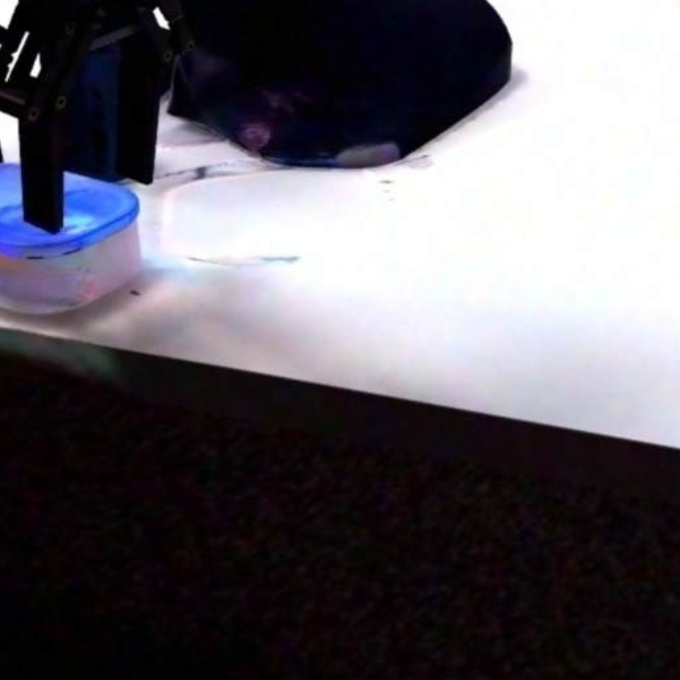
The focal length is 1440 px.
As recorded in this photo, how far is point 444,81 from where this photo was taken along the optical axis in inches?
41.20

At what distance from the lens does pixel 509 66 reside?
1.123 meters

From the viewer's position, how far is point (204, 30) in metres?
1.031

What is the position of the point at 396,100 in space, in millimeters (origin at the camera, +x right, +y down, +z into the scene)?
(40, -171, 1018)

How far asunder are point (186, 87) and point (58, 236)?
30.1 centimetres

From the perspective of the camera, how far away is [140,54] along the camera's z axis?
78.3 cm

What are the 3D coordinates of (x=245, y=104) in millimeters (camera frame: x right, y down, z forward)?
(-67, -168, 1015)

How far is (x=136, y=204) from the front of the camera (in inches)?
32.30

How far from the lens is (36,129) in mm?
733

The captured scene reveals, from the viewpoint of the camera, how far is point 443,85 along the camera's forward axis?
41.06 inches

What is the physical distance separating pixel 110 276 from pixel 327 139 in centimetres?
23.7

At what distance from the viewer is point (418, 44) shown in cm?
106.6

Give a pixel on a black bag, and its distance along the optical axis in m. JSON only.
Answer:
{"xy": [324, 54], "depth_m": 1.031}
